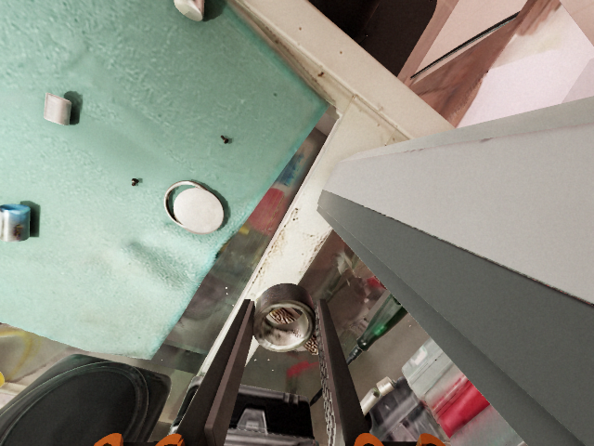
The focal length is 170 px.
### Required end-effector translation to the silver metal disc, in metres?
left 0.066 m; up 0.070 m; forward 0.037 m

### You're looking through the wrist camera. How would you move to aim straight at the green screwdriver, in metres?
right 0.106 m; down 0.042 m

### Tell me whether the jaws would still fall short of the green screwdriver once pushed 0.03 m along their axis.
yes

